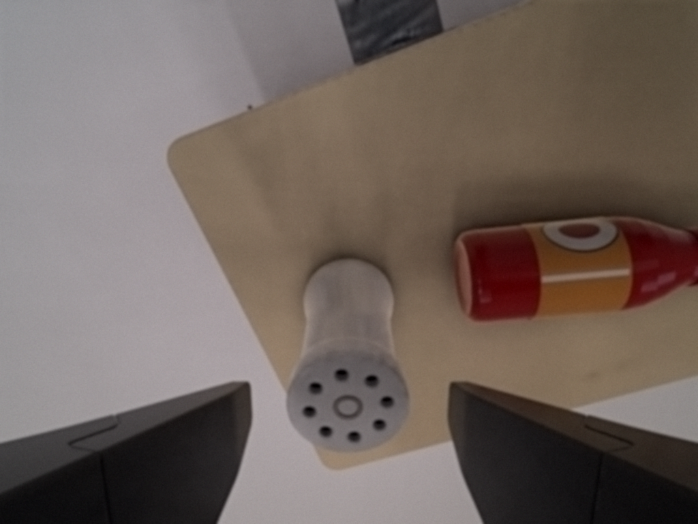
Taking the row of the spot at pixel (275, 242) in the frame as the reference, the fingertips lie below it.
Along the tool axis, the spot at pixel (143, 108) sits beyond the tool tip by 150mm.
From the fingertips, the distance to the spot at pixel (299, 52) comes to 179mm.
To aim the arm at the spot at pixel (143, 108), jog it 105mm left and 76mm up.
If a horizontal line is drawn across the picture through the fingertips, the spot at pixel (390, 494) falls below it.
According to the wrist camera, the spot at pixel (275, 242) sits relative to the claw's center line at 25mm up.
